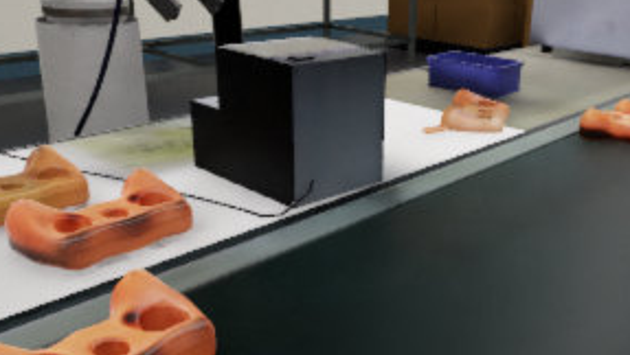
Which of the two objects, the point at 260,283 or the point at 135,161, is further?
the point at 135,161

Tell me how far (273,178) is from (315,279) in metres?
0.177

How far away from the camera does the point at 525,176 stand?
827 millimetres

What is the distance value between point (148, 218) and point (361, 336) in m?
0.232

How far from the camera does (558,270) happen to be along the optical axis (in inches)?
23.55

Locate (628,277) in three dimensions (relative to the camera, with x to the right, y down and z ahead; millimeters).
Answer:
(264, 84, 584)

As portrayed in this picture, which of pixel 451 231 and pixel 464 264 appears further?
pixel 451 231

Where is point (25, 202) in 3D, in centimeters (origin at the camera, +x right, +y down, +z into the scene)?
(-23.1, 2.1, 63.6)

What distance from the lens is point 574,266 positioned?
60.5 cm

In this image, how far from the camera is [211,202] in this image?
0.747m

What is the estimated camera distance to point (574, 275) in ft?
1.935

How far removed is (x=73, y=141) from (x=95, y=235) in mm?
364

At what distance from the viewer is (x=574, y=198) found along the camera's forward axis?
759mm

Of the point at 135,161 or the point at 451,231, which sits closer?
the point at 451,231

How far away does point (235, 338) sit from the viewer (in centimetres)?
51.2

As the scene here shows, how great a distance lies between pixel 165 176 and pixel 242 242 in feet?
0.629

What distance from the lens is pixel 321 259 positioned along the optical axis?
627mm
